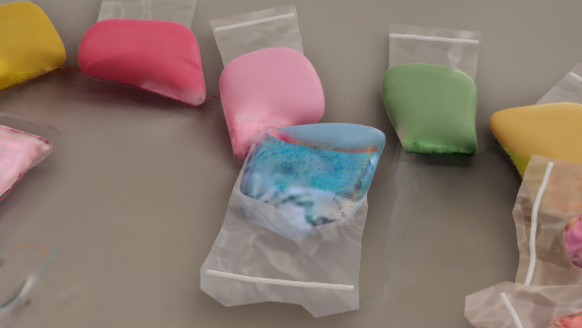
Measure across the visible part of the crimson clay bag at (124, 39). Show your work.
Physical span ≈ 5.1 cm
Edges: (82, 37), (197, 44)
Span in pixels = √((197 - 82)² + (44 - 37)²) = 115 px
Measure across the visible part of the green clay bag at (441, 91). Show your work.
Physical span ≈ 4.1 cm
Edges: (381, 88), (477, 93)
Span in pixels = √((477 - 381)² + (93 - 88)²) = 96 px
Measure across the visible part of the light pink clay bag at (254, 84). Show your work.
Physical span ≈ 4.2 cm
Edges: (220, 92), (315, 70)
Span in pixels = √((315 - 220)² + (92 - 70)²) = 98 px
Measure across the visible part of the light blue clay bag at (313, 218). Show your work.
Physical span ≈ 5.5 cm
Edges: (228, 205), (363, 226)
Span in pixels = √((363 - 228)² + (226 - 205)²) = 137 px
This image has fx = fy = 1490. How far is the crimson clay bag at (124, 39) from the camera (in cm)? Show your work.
Depth = focal length × physical span / span in pixels = 1490 × 5.1 / 115 = 66.1 cm
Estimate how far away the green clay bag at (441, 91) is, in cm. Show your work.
Depth = focal length × physical span / span in pixels = 1490 × 4.1 / 96 = 63.6 cm
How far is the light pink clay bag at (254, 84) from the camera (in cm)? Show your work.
Depth = focal length × physical span / span in pixels = 1490 × 4.2 / 98 = 63.9 cm
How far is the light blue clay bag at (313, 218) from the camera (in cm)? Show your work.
Depth = focal length × physical span / span in pixels = 1490 × 5.5 / 137 = 59.8 cm
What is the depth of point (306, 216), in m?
0.589
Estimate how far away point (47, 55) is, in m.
0.658
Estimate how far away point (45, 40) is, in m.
0.661
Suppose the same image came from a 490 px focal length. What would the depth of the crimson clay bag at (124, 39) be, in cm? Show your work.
Depth = focal length × physical span / span in pixels = 490 × 5.1 / 115 = 21.7 cm
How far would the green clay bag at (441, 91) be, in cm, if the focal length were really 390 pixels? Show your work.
Depth = focal length × physical span / span in pixels = 390 × 4.1 / 96 = 16.7 cm
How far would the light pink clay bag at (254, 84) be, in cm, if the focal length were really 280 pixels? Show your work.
Depth = focal length × physical span / span in pixels = 280 × 4.2 / 98 = 12.0 cm
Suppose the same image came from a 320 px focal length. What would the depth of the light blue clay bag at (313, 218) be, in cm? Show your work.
Depth = focal length × physical span / span in pixels = 320 × 5.5 / 137 = 12.8 cm
